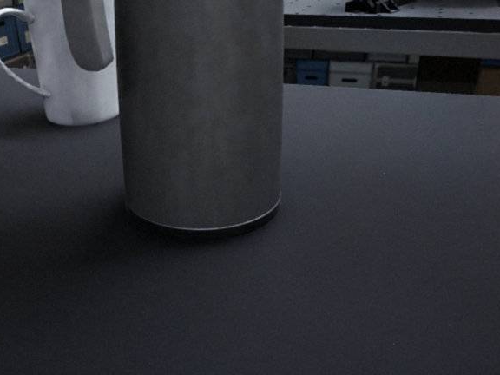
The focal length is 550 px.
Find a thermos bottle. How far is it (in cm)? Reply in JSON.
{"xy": [182, 58], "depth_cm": 26.4}
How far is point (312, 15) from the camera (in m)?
0.631
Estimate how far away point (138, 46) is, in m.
0.273
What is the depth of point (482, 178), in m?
0.360
